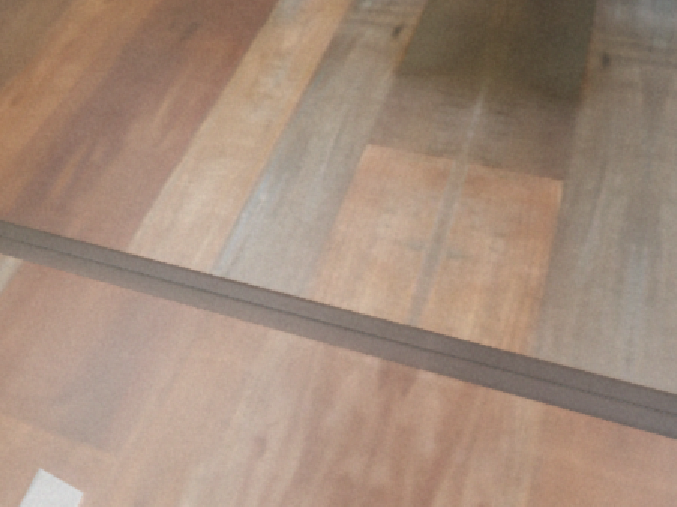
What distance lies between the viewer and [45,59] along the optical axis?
569 mm

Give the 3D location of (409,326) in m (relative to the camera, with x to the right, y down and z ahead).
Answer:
(0.032, 0.034, 0.426)

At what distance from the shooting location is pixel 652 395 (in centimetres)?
40.2

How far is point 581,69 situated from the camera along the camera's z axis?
548mm

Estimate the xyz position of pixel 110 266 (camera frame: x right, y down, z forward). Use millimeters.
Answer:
(-121, 7, 450)

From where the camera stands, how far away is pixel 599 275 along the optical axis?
17.53 inches

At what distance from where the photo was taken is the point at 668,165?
493 millimetres

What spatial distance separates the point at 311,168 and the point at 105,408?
180mm

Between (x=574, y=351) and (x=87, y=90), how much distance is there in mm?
334

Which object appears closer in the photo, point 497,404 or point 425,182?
point 497,404

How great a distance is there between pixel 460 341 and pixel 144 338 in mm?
150

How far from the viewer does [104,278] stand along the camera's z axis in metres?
0.445

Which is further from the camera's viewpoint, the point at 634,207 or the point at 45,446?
the point at 634,207

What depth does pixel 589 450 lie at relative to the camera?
15.20 inches

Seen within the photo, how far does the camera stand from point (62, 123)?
525 millimetres

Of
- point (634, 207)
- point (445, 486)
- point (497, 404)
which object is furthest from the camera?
point (634, 207)

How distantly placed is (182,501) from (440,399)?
121mm

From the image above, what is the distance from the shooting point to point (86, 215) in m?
0.475

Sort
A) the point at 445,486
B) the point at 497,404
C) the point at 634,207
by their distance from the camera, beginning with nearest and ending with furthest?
the point at 445,486 → the point at 497,404 → the point at 634,207

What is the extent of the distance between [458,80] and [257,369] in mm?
238

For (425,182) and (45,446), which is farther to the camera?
(425,182)

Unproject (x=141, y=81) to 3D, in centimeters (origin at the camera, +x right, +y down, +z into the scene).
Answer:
(-12.9, -11.3, 55.1)

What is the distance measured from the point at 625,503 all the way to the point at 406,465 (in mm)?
85
